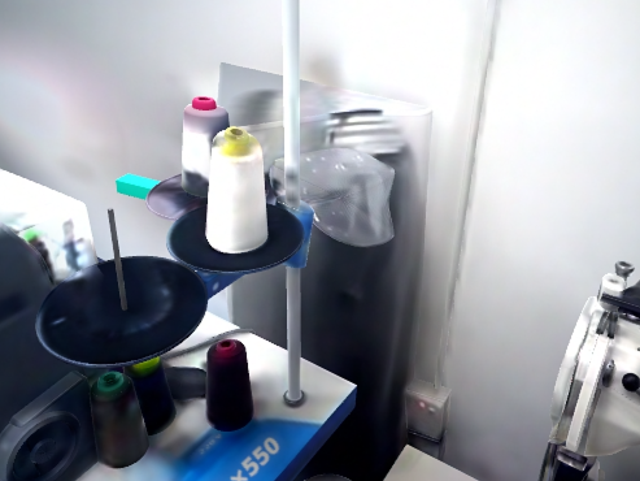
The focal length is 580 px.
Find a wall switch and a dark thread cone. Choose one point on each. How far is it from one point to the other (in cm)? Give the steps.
Wall switch: pixel (427, 410), depth ≈ 126.1 cm
Dark thread cone: pixel (230, 384), depth ≈ 75.7 cm
Offset in the image plane ≈ 38.8 cm
Depth offset = 126.1 - 75.7 = 50.4 cm
Distance = √(offset in the image plane² + depth offset²) = √(38.8² + 50.4²) = 63.6 cm
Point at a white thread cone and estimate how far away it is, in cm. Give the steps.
Pixel: (236, 209)
Edge pixels: (229, 127), (238, 252)
Apparent span = √((238 - 229)² + (252 - 127)²) = 125 px
Real span ≈ 12.7 cm
Distance from the camera = focal length · real span / apparent span = 580 · 12.7 / 125 = 58.9 cm
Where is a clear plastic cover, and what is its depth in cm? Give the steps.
Pixel: (364, 215)
Edge pixels: (347, 148), (347, 244)
Apparent span = 244 - 148 = 96 px
Real span ≈ 14.6 cm
Distance from the camera = focal length · real span / apparent span = 580 · 14.6 / 96 = 88.2 cm
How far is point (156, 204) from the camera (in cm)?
71.5
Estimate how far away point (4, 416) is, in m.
0.630
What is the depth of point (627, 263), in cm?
59.9
